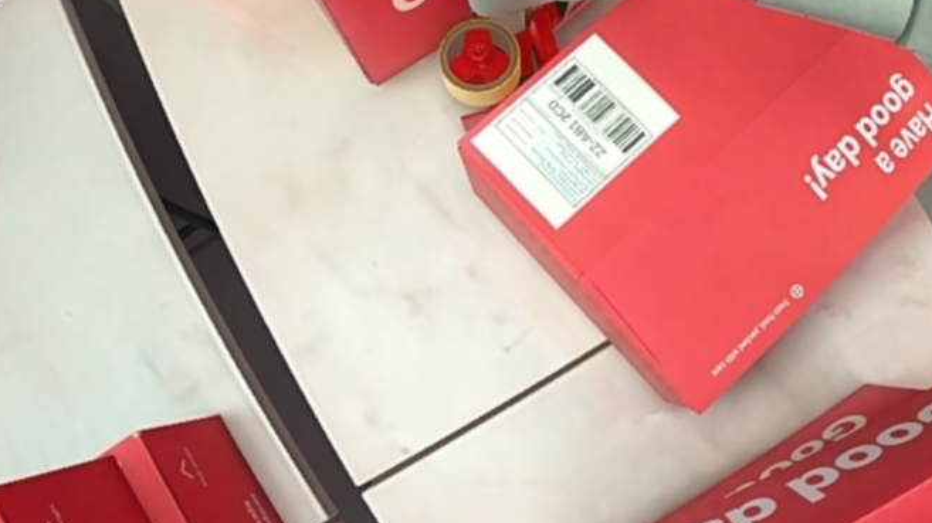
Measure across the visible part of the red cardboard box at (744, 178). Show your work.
Actual span ≈ 31.8 cm
Endpoints: (598, 18), (835, 278)
Span in the image = √((835 − 598)² + (278 − 18)²) = 352 px
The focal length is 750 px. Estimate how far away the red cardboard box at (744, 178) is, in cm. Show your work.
Distance = focal length × actual span ÷ span in the image = 750 × 31.8 ÷ 352 = 67.8 cm
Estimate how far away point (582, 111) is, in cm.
65.4
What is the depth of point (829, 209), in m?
0.635
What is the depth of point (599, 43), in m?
0.663
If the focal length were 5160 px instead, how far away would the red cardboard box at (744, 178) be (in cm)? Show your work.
Distance = focal length × actual span ÷ span in the image = 5160 × 31.8 ÷ 352 = 466.2 cm
